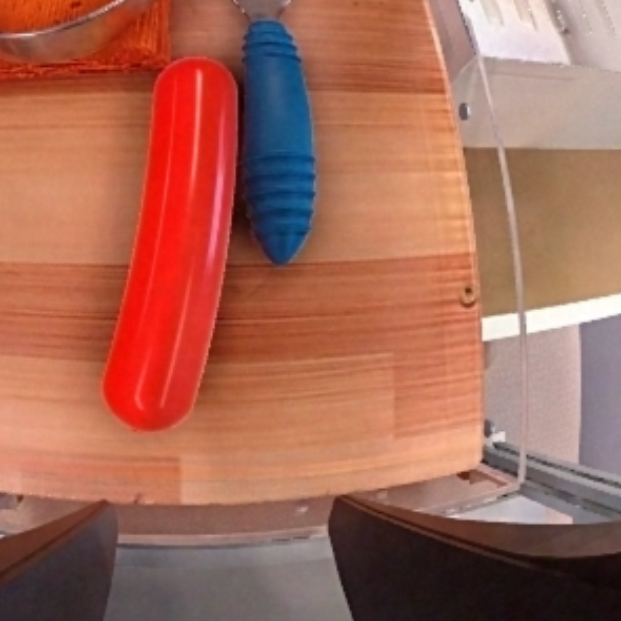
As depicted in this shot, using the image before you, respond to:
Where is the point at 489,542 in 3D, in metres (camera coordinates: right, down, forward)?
(0.022, 0.028, 0.054)

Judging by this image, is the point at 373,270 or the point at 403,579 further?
the point at 373,270

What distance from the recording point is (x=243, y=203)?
0.16m

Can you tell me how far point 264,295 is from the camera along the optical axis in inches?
6.16

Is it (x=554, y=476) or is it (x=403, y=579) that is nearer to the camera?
(x=403, y=579)

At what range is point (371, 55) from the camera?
0.550ft

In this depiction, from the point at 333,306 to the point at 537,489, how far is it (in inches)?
19.37

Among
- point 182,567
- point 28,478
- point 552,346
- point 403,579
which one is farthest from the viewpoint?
point 552,346

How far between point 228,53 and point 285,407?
12.0 cm

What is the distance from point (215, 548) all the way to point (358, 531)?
17.39 inches

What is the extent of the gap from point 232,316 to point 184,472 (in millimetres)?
52

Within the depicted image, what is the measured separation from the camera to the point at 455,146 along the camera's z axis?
17.3 centimetres

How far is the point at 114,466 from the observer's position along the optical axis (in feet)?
0.48

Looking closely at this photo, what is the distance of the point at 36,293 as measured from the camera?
141mm

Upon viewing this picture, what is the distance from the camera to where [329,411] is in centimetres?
16.0

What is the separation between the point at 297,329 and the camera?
15.9cm

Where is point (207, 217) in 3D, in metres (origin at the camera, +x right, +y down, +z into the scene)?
(-0.027, -0.024, 0.129)
